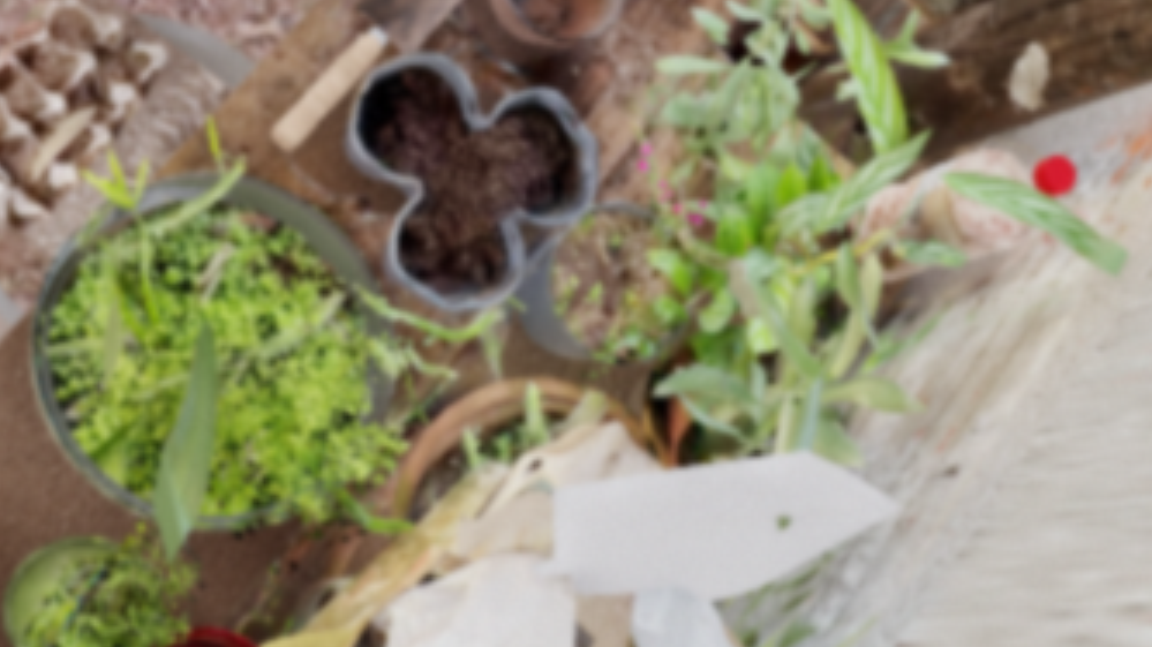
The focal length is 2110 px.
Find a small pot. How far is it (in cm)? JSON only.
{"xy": [105, 603], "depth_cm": 151.1}
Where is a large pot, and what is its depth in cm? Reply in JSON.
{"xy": [281, 340], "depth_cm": 157.8}
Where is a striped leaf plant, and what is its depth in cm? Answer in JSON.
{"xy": [866, 74], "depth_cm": 162.1}
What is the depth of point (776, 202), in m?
1.714
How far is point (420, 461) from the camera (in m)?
1.640
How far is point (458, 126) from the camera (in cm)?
171.1
